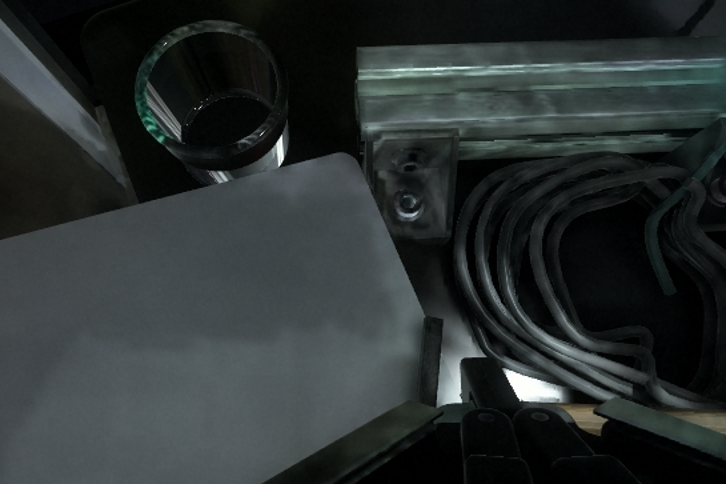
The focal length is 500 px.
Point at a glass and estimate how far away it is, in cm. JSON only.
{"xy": [216, 136], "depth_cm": 25.6}
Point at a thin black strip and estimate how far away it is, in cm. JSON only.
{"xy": [432, 343], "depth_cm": 20.4}
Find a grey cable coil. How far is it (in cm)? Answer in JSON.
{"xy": [577, 370], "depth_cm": 22.5}
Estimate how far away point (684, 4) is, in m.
0.291
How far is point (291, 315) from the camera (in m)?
0.199
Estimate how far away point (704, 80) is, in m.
0.235
